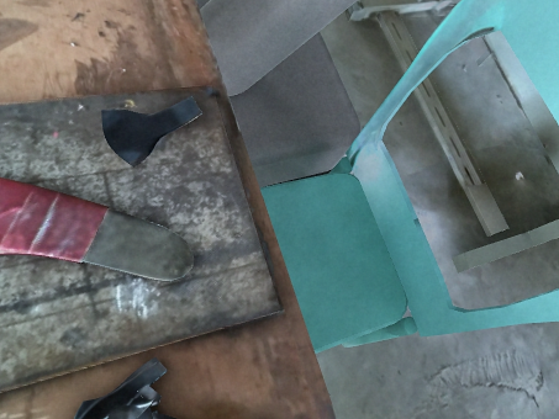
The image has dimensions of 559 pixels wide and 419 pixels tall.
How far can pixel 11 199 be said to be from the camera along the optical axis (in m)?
0.349

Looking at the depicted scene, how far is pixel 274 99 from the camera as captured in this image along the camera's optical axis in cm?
105.7

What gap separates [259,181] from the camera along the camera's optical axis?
1.116m

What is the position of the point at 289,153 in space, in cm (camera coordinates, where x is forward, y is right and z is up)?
(103.2, 2.3, 12.6)

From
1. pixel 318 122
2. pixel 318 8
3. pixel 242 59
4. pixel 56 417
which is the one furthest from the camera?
pixel 318 122

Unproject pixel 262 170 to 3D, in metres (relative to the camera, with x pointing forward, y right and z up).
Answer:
(1.052, -0.039, 0.089)

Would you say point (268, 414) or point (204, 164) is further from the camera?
point (204, 164)

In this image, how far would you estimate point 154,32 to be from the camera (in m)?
0.461

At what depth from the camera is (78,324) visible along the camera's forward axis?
0.335 metres

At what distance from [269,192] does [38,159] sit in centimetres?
56.8

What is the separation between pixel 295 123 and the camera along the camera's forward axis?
1.048m

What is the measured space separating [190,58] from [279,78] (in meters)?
0.647

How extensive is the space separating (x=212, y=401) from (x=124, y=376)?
70mm

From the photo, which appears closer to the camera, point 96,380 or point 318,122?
point 96,380

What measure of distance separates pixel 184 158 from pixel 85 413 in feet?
0.696

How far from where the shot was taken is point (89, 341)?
333 millimetres

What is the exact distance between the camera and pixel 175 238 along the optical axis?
37.2 centimetres
